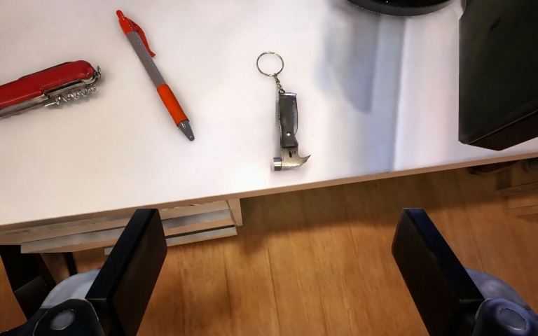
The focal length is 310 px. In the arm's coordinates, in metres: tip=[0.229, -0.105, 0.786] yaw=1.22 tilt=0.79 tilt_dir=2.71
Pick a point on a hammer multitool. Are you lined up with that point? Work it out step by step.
Hammer multitool: pixel (290, 120)
Where the gripper would land, going straight down: (248, 240)
Error right in the picture ≈ 0.024 m
Error up in the picture ≈ 0.089 m
Picture right, in the arm's axes = (cos(yaw), sin(yaw)) = (cos(1.22), sin(1.22)) = (0.344, 0.939)
Picture up, in the arm's axes = (-sin(yaw), cos(yaw)) = (-0.939, 0.344)
Move = error right · picture right + error up · picture up = 0.024 · (0.344, 0.939) + 0.089 · (-0.939, 0.344) = (-0.075, 0.053) m
New position = tip + move = (0.229, -0.105) + (-0.075, 0.053) = (0.154, -0.052) m
Length of the move = √((-0.075)² + 0.053²) = 0.092 m
Lined up (within 0.02 m)? 0.092 ≥ 0.02, so no
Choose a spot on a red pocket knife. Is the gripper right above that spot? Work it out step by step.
Red pocket knife: pixel (65, 79)
Where the gripper would land, going straight down: (248, 240)
Error right in the picture ≈ -0.163 m
Error up in the picture ≈ 0.118 m
Picture right, in the arm's axes = (cos(yaw), sin(yaw)) = (cos(1.22), sin(1.22)) = (0.344, 0.939)
Picture up, in the arm's axes = (-sin(yaw), cos(yaw)) = (-0.939, 0.344)
Move = error right · picture right + error up · picture up = -0.163 · (0.344, 0.939) + 0.118 · (-0.939, 0.344) = (-0.167, -0.112) m
New position = tip + move = (0.229, -0.105) + (-0.167, -0.112) = (0.062, -0.217) m
Length of the move = √((-0.167)² + (-0.112)²) = 0.201 m
Lined up (within 0.02 m)? 0.201 ≥ 0.02, so no
